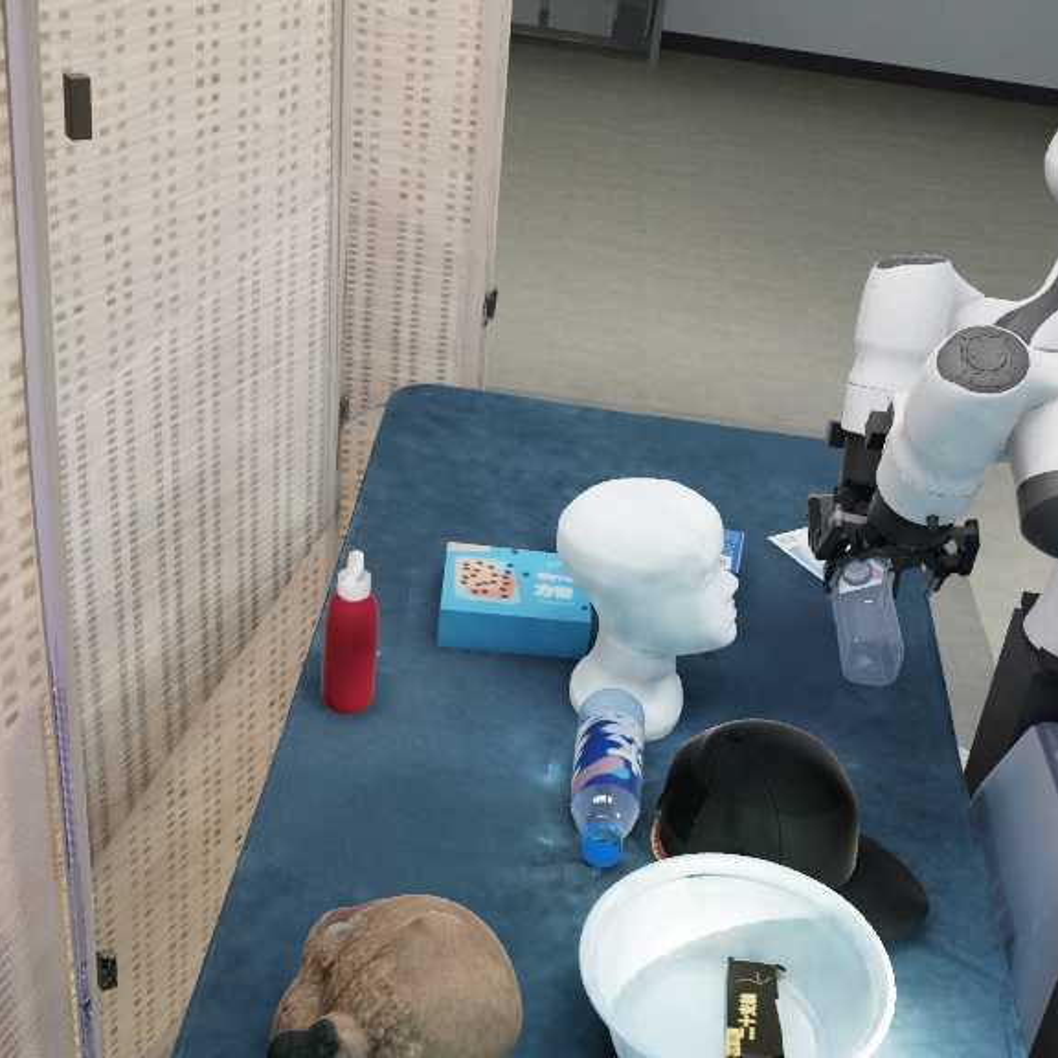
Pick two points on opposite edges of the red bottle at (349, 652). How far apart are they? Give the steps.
Physical size ~ 5.3 cm
Edges: (323, 651), (376, 654)
Size in pixels = sqrt((376 - 323)**2 + (654 - 651)**2) = 53 px
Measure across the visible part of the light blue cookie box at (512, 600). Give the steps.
Physical size ~ 16.7 cm
Edges: (441, 593), (591, 608)
Size in pixels = sqrt((591 - 441)**2 + (608 - 593)**2) = 151 px
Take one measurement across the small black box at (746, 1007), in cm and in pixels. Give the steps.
Physical size ~ 4.9 cm
Edges: (724, 1007), (780, 1008)
Size in pixels = sqrt((780 - 724)**2 + (1008 - 1007)**2) = 56 px
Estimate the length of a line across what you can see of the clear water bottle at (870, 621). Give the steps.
Physical size ~ 5.8 cm
Edges: (837, 627), (897, 618)
Size in pixels = sqrt((897 - 837)**2 + (627 - 618)**2) = 61 px
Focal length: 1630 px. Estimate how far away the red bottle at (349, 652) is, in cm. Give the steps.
Depth = focal length * physical size / size in pixels = 1630 * 5.3 / 53 = 163.0 cm
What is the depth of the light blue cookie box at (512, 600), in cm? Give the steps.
Depth = focal length * physical size / size in pixels = 1630 * 16.7 / 151 = 180.3 cm
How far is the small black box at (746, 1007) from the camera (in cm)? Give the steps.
Depth = focal length * physical size / size in pixels = 1630 * 4.9 / 56 = 142.6 cm
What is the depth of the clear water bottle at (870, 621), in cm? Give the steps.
Depth = focal length * physical size / size in pixels = 1630 * 5.8 / 61 = 155.0 cm
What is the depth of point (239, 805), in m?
2.103
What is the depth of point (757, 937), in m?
1.442
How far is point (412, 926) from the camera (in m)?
1.170
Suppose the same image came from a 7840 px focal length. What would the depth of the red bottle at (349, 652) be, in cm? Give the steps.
Depth = focal length * physical size / size in pixels = 7840 * 5.3 / 53 = 784.0 cm
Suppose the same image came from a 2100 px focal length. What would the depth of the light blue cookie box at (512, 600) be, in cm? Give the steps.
Depth = focal length * physical size / size in pixels = 2100 * 16.7 / 151 = 232.3 cm
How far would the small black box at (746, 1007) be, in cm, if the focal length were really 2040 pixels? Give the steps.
Depth = focal length * physical size / size in pixels = 2040 * 4.9 / 56 = 178.5 cm
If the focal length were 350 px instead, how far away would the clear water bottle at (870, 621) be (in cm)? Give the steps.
Depth = focal length * physical size / size in pixels = 350 * 5.8 / 61 = 33.3 cm
